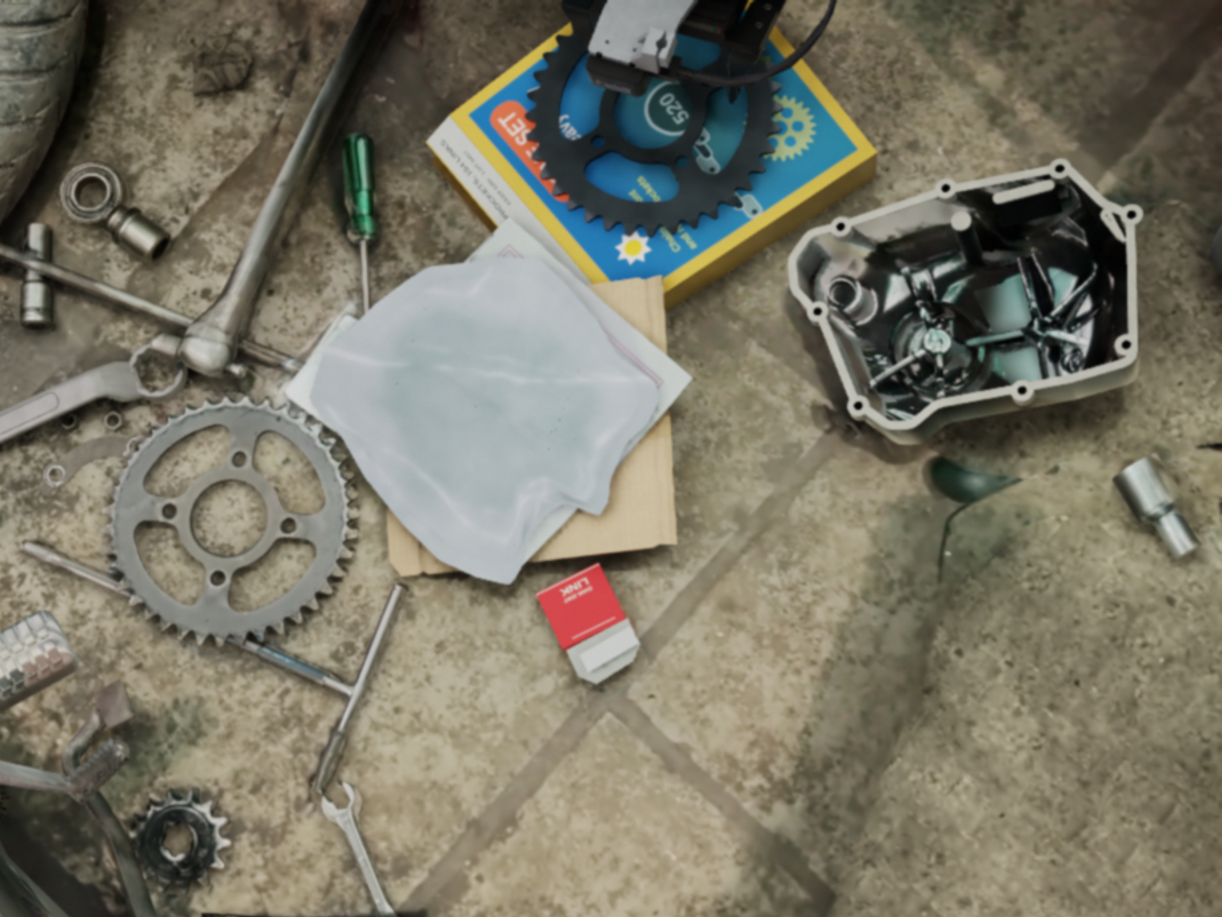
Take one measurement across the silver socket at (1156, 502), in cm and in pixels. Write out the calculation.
Physical span ≈ 7.5 cm
Endpoints: (1132, 464), (1189, 553)
Span in the image = sqrt((1189 - 1132)^2 + (553 - 464)^2) = 106 px
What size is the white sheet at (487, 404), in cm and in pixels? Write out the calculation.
Physical span ≈ 21.6 cm
Endpoints: (392, 291), (572, 505)
Span in the image = sqrt((572 - 392)^2 + (505 - 291)^2) = 280 px
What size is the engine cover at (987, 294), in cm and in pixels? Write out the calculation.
Physical span ≈ 22.9 cm
Endpoints: (825, 341), (1136, 253)
Span in the image = sqrt((1136 - 825)^2 + (341 - 253)^2) = 323 px
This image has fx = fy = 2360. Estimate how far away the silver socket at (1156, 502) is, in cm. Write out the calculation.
Distance = focal length * physical span / span in the image = 2360 * 7.5 / 106 = 167.0 cm
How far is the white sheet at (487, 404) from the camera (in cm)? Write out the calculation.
Distance = focal length * physical span / span in the image = 2360 * 21.6 / 280 = 182.1 cm
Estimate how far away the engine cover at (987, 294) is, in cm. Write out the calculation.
Distance = focal length * physical span / span in the image = 2360 * 22.9 / 323 = 167.3 cm
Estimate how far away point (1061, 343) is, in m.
1.73
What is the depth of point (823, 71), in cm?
180.1
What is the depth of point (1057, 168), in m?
1.66
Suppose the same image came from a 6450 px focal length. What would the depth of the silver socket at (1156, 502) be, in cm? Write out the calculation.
Distance = focal length * physical span / span in the image = 6450 * 7.5 / 106 = 456.4 cm
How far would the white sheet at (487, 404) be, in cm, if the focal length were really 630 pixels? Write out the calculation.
Distance = focal length * physical span / span in the image = 630 * 21.6 / 280 = 48.6 cm
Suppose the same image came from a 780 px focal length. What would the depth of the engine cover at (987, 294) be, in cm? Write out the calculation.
Distance = focal length * physical span / span in the image = 780 * 22.9 / 323 = 55.3 cm
